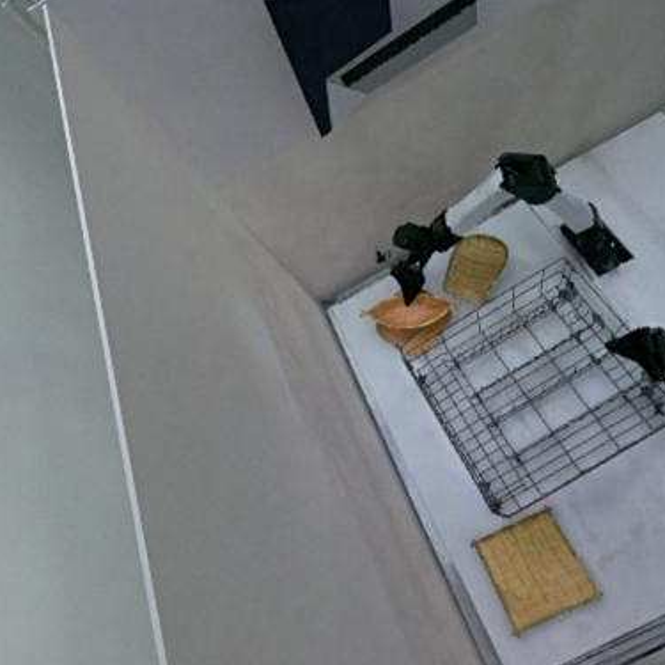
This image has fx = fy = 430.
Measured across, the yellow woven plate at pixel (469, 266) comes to 0.16m.
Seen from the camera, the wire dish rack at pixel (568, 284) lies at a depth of 1.14m.
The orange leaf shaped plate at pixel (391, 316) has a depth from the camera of 1.27m.
